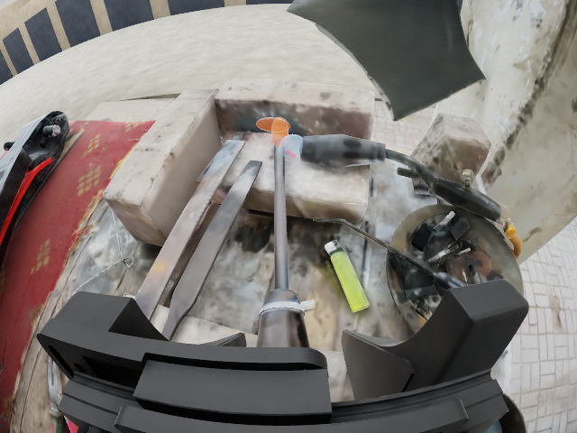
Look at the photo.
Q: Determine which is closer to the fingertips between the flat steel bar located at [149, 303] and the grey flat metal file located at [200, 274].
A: grey flat metal file
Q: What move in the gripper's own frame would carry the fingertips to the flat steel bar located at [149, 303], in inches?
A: left by 4.7; down by 0.8; forward by 1.7
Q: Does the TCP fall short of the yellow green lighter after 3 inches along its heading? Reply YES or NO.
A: YES.
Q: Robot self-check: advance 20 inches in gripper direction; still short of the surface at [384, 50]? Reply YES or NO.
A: NO.
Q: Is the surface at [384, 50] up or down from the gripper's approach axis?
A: up
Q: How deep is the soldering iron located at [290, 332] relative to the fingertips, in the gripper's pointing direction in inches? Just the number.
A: 0.2
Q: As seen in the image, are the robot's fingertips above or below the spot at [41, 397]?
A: Above.
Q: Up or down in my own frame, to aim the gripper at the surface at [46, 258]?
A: down
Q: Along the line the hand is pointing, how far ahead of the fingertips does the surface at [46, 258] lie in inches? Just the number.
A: 5.2
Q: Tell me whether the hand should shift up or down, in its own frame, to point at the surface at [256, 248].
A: down
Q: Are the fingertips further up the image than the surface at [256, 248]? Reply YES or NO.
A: NO.
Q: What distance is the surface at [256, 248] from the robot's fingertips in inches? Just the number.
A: 6.3
